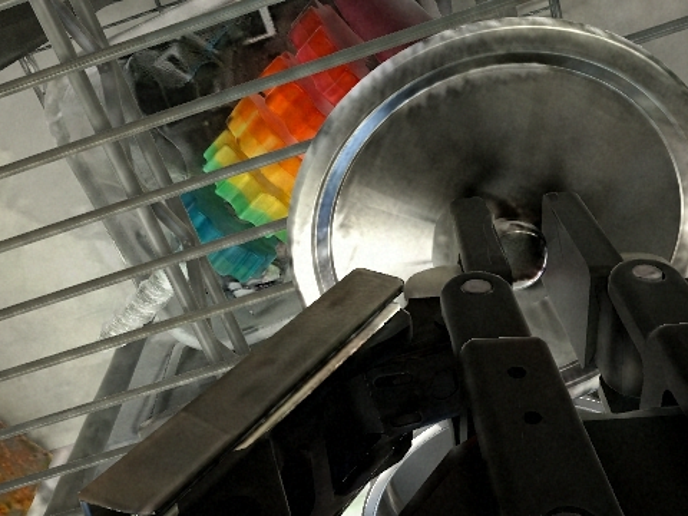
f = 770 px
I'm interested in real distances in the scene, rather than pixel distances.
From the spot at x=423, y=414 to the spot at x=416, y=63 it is 0.071 metres.
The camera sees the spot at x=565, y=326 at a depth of 0.154 metres.
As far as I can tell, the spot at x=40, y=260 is 1.030 metres from the camera.
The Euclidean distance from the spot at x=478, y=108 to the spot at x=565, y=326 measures 0.049 metres.
